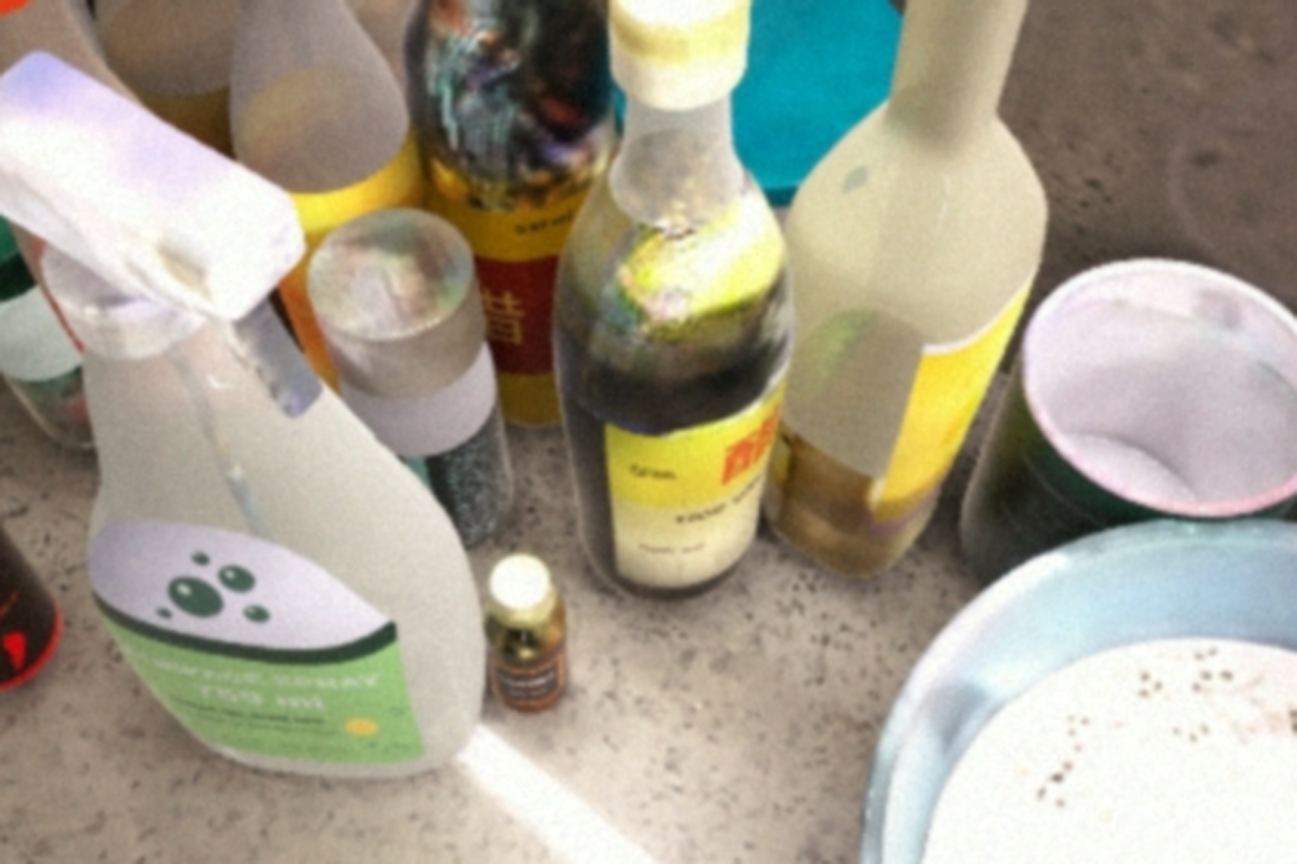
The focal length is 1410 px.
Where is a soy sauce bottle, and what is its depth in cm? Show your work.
Location: (689, 339)
Endpoints: (553, 347), (792, 347)
Size in pixels = 792 - 553 = 239 px
Actual size ~ 6.6 cm
Distance from the camera = focal length * actual size / size in pixels = 1410 * 6.6 / 239 = 38.9 cm
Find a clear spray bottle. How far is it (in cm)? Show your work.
Location: (268, 631)
Endpoints: (86, 552), (460, 545)
Size in pixels = sqrt((460 - 86)**2 + (552 - 545)**2) = 374 px
Actual size ~ 10.0 cm
Distance from the camera = focal length * actual size / size in pixels = 1410 * 10.0 / 374 = 37.7 cm
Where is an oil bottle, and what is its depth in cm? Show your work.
Location: (874, 392)
Endpoints: (784, 223), (1014, 322)
Size in pixels = sqrt((1014 - 784)**2 + (322 - 223)**2) = 250 px
Actual size ~ 6.9 cm
Distance from the camera = focal length * actual size / size in pixels = 1410 * 6.9 / 250 = 38.9 cm
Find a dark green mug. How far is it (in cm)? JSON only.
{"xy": [1101, 373], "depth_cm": 48.6}
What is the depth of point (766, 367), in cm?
38.5
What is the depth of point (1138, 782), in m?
0.427
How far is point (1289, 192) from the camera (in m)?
0.402
